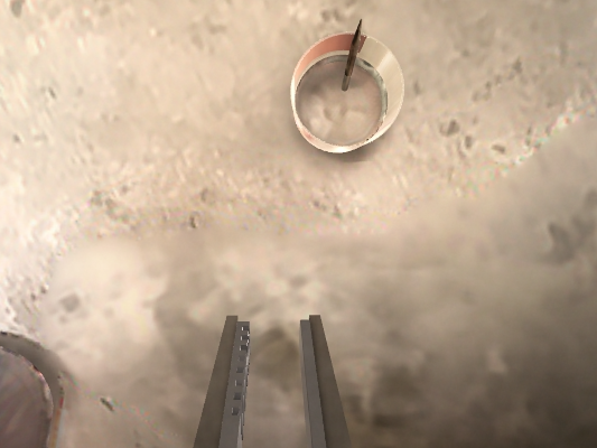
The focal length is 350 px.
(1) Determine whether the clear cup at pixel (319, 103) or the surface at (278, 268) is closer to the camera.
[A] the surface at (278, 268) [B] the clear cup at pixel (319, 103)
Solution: B
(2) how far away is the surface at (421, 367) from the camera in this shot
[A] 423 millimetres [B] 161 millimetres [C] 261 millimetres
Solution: C
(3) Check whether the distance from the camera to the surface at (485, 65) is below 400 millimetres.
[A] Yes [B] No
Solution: A
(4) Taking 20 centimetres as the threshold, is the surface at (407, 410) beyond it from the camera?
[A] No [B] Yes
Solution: B
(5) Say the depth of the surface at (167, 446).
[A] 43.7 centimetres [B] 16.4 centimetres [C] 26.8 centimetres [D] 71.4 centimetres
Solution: C
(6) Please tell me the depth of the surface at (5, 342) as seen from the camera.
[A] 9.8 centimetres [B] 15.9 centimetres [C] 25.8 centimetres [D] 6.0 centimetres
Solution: C
